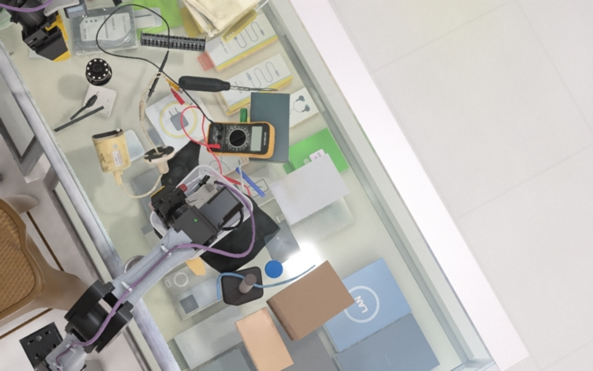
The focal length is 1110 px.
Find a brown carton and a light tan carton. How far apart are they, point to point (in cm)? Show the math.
Brown carton: at (300, 307), depth ≈ 218.7 cm
Light tan carton: at (261, 348), depth ≈ 228.2 cm
Difference in the image plane ≈ 12.4 cm
Depth difference = 228.2 - 218.7 = 9.5 cm
Total distance = sqrt(difference in the image plane^2 + depth difference^2) = sqrt(12.4^2 + 9.5^2) = 15.6 cm
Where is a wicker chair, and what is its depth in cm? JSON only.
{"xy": [44, 287], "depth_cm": 272.1}
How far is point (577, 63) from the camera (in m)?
3.369
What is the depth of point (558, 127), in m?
3.334
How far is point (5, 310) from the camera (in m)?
2.685
